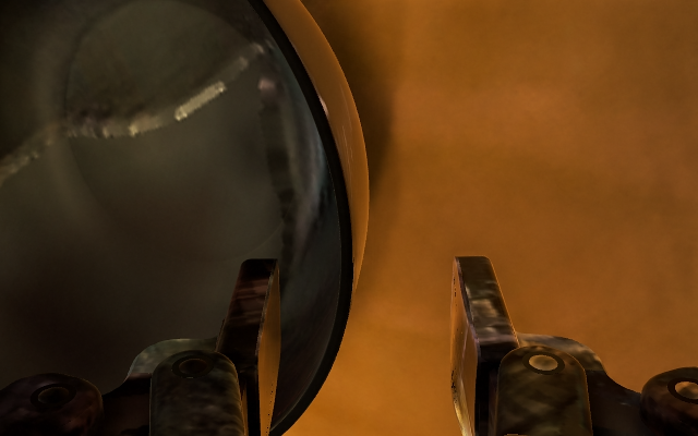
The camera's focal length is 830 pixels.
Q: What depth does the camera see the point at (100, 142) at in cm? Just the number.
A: 27.8
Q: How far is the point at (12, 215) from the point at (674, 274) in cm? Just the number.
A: 21.2
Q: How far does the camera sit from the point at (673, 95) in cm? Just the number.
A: 20.7
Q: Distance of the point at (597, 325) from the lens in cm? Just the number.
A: 23.7
